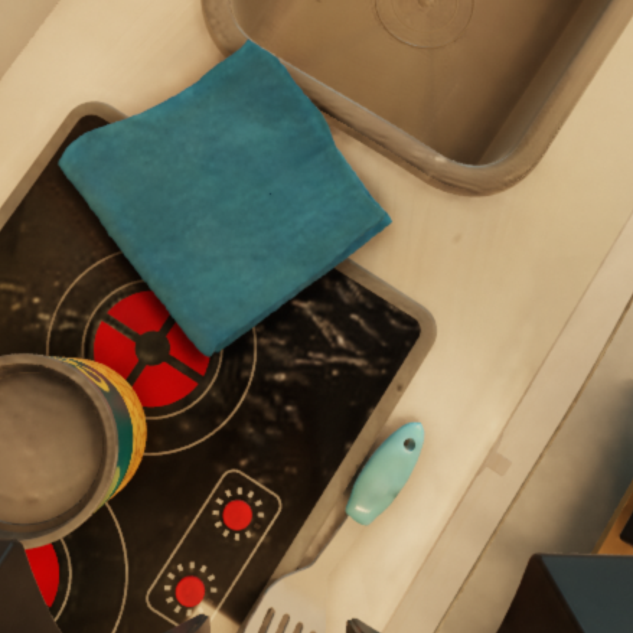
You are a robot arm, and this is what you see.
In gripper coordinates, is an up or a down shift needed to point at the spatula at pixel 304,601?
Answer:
It's down in the gripper's frame.
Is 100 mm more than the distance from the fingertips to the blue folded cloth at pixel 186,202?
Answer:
No.
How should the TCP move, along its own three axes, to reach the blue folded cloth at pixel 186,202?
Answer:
Shift 4.3 cm left, 7.4 cm up and 15.3 cm forward.
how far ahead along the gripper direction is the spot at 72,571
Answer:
The spot at 72,571 is 8.1 cm ahead.
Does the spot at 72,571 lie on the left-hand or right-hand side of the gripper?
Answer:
I'd say left.
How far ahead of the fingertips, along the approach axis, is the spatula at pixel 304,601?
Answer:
About 7.9 cm.
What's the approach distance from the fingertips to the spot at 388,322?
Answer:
About 14.0 cm, forward only.
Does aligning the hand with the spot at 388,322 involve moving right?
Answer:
Yes.
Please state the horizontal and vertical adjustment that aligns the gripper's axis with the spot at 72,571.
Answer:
The in-plane displacement from the gripper axis to the spot at 72,571 amounts to 8.9 cm left and 6.7 cm down.
